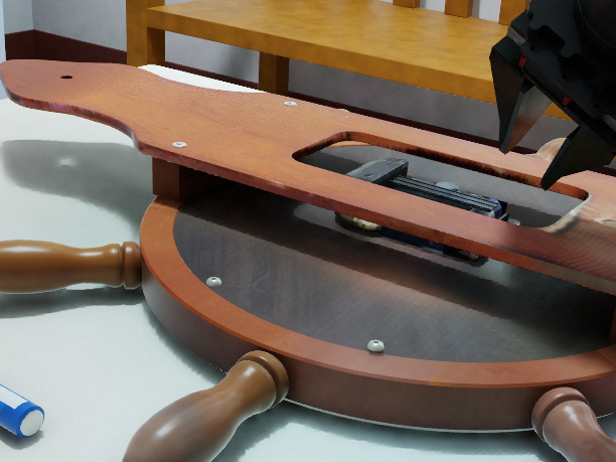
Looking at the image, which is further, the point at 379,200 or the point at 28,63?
the point at 28,63

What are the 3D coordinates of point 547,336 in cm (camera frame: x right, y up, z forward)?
(11.6, -5.1, 44.0)

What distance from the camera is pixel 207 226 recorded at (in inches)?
21.22

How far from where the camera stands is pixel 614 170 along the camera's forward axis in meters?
2.106

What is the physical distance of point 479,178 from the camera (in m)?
0.634

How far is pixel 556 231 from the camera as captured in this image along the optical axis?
47.2cm

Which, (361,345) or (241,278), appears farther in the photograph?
(241,278)

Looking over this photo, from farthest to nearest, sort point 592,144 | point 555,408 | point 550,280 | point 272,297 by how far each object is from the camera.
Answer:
point 550,280 > point 272,297 > point 592,144 > point 555,408

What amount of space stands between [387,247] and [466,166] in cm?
8.7

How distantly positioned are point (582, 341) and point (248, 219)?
0.211 meters

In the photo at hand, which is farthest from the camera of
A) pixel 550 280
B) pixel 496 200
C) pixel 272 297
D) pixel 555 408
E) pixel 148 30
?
pixel 148 30

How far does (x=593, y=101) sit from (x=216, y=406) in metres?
0.211

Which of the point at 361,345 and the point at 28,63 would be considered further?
the point at 28,63

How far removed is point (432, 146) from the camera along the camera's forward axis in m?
0.587

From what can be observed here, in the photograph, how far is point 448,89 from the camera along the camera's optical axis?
1632mm

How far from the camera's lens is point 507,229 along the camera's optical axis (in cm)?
47.0

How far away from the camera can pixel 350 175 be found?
55.0 cm

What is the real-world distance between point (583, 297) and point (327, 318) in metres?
0.140

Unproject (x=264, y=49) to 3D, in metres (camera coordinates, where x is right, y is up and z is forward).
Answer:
(-0.087, 0.362, 1.834)

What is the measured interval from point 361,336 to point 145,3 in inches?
65.69

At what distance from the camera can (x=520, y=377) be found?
1.328ft

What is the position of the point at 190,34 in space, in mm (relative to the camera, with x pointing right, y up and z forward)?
(-244, 410, 1927)

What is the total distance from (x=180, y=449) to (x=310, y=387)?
0.077 m
